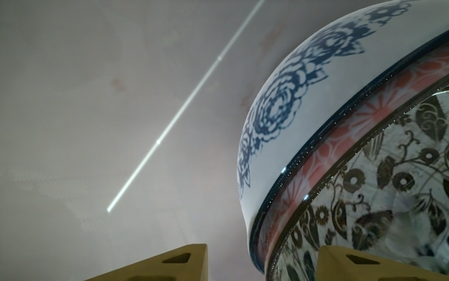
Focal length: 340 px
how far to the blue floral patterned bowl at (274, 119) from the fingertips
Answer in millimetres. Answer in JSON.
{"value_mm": 38}
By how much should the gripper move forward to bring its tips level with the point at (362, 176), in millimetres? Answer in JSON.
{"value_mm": 60}
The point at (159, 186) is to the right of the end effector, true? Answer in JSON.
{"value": false}
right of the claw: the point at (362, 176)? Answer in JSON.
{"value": true}
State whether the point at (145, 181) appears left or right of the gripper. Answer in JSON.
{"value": "left"}
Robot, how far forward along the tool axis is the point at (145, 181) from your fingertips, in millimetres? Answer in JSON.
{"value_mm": 59}
